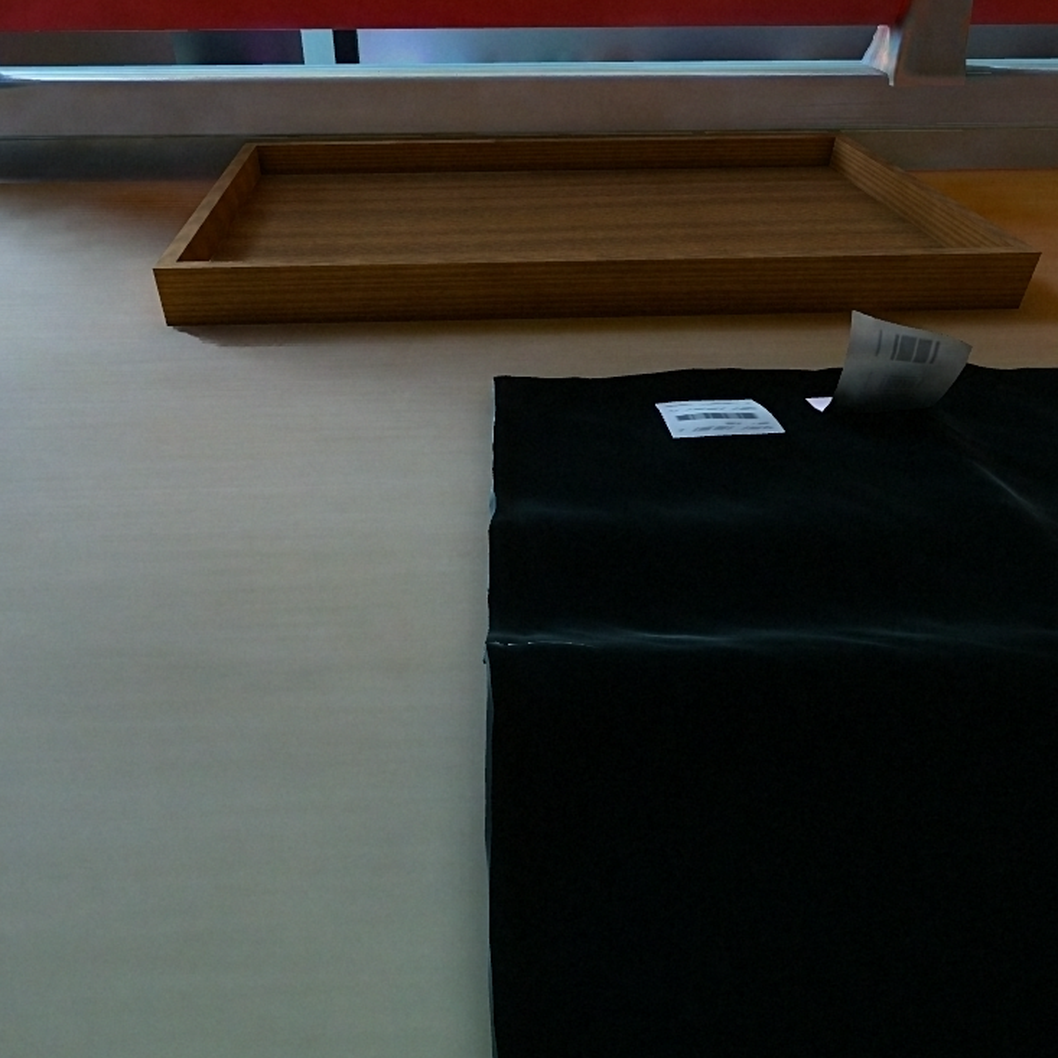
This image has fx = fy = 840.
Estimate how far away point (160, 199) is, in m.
0.532
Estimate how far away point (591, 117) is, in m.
0.568
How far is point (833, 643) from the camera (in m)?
0.200
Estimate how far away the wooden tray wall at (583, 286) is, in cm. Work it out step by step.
True size ≈ 39.0 cm
Edge pixels: (158, 294), (1030, 278)
Apparent size = √((1030 − 158)² + (294 − 278)²) = 872 px
Distance = focal length × true size / apparent size = 840 × 39.0 / 872 = 37.6 cm
